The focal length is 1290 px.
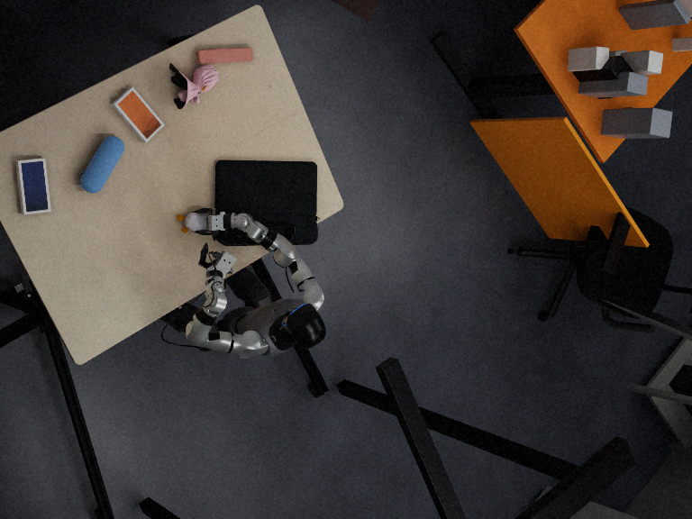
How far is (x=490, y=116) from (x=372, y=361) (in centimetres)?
124.7

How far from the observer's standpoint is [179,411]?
5265mm

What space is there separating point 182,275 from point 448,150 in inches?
72.55

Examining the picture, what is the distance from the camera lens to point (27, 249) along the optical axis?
4126 mm

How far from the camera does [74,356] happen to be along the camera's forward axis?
423.1 centimetres

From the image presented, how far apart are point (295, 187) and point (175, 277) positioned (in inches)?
21.00

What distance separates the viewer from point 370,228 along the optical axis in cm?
566.0

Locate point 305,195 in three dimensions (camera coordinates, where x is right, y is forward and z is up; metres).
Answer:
(-0.145, 4.568, 0.225)

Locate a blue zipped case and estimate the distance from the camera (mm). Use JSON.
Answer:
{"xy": [103, 159], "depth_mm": 4162}

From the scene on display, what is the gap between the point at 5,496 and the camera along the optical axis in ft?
16.163

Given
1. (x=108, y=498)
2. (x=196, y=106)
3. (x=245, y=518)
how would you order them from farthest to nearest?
(x=245, y=518), (x=108, y=498), (x=196, y=106)

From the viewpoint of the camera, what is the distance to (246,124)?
4482mm

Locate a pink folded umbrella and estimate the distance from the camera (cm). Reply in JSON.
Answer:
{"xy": [202, 82], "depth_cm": 430.6}

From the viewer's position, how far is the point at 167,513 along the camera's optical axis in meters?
4.985

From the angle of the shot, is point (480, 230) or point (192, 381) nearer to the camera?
point (192, 381)

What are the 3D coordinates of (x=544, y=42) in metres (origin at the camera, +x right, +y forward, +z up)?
(0.792, 5.136, 0.864)

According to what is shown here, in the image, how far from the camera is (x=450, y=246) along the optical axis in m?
5.884

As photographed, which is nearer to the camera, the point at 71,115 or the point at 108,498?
the point at 71,115

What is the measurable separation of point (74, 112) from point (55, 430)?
1.436m
